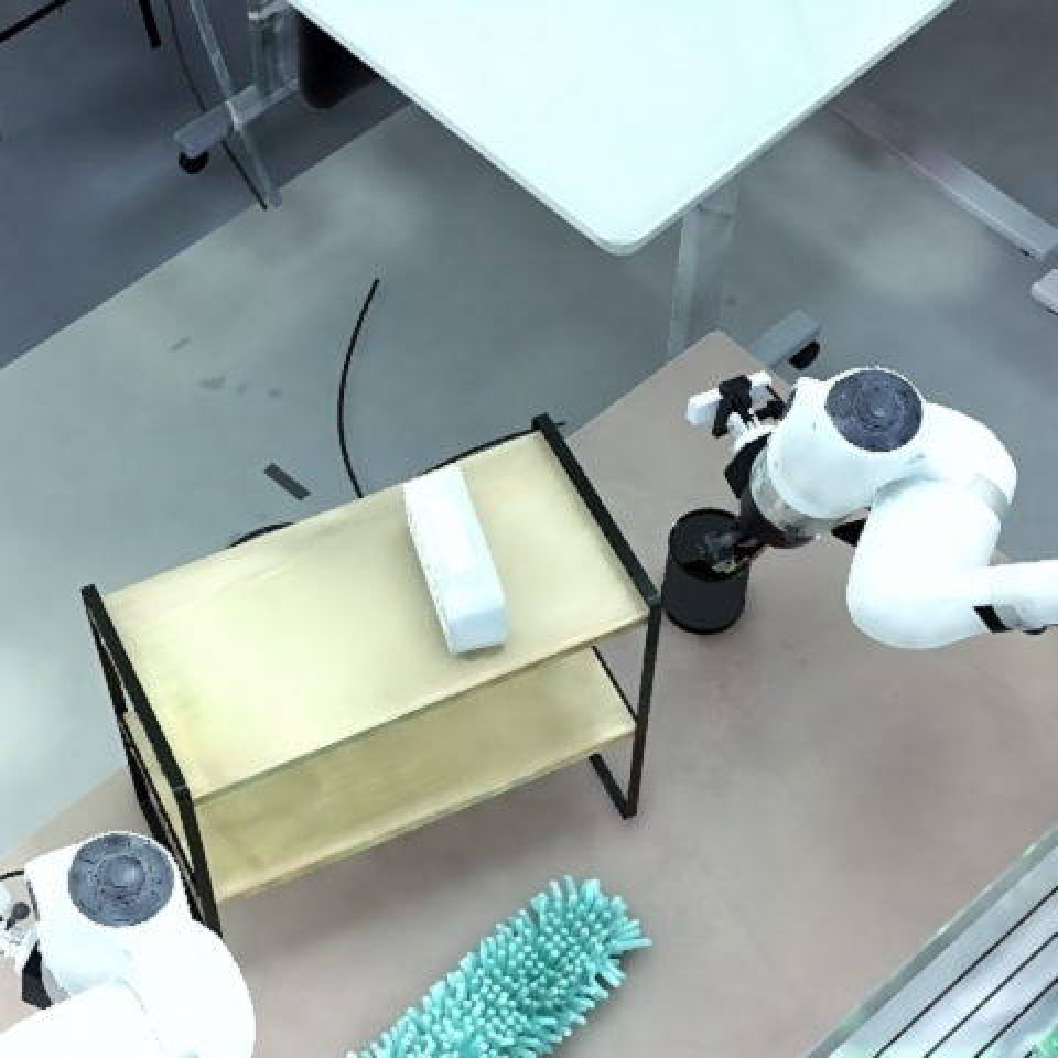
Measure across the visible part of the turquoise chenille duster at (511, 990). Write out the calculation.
Actual size ~ 10.5 cm
Opposite edges: (477, 954), (559, 1042)
Size in pixels = sqrt((559 - 477)**2 + (1042 - 954)**2) = 120 px
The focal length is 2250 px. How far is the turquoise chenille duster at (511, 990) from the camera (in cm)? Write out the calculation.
Depth = focal length * actual size / size in pixels = 2250 * 10.5 / 120 = 196.9 cm
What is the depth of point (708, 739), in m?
2.06
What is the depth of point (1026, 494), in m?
3.24
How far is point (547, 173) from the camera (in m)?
2.49
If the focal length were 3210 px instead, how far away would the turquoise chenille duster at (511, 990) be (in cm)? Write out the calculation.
Depth = focal length * actual size / size in pixels = 3210 * 10.5 / 120 = 280.9 cm
